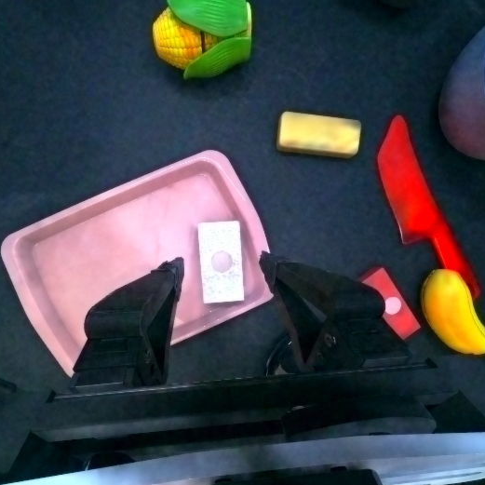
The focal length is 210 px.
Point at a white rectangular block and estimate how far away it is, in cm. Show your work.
Location: (217, 247)
Opposite edges: (218, 221), (223, 301)
Apparent size = √((223 - 218)² + (301 - 221)²) = 80 px
Real size ≈ 7.0 cm
Depth = focal length · real size / apparent size = 210 · 7.0 / 80 = 18.4 cm
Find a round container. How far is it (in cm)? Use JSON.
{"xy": [483, 125], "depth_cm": 16.4}
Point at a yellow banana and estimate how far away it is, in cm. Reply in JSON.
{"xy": [452, 303], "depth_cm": 18.9}
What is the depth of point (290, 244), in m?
0.21
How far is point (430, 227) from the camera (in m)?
0.21
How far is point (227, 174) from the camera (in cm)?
18.7
